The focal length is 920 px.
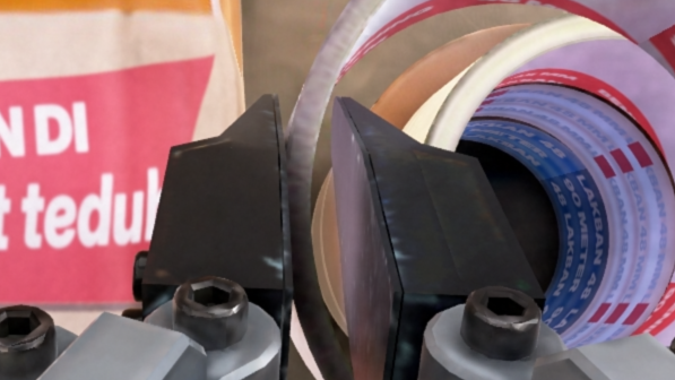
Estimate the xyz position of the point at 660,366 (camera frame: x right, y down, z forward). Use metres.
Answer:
(0.018, 0.010, 0.054)

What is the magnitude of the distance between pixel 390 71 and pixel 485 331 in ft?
0.936

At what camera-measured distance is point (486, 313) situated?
0.210ft

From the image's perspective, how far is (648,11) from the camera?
14.8 centimetres

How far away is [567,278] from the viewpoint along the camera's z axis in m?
0.328

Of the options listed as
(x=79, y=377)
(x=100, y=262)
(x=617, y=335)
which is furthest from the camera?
(x=617, y=335)

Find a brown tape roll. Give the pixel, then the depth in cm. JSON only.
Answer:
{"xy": [647, 173], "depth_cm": 26.7}

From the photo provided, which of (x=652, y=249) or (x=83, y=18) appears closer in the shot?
(x=83, y=18)

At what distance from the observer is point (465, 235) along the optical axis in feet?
0.270

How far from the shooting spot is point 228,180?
88 mm

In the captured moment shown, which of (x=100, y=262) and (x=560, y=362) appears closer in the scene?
(x=560, y=362)

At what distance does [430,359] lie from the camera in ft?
0.214

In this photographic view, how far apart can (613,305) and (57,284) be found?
0.160 m

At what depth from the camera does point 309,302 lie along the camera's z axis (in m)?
0.104

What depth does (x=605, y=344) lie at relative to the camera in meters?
0.055

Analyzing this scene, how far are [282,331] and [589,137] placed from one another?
0.224 meters

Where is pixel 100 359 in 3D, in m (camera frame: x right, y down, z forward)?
(-0.013, 0.009, 0.049)

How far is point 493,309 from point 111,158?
16.8 centimetres
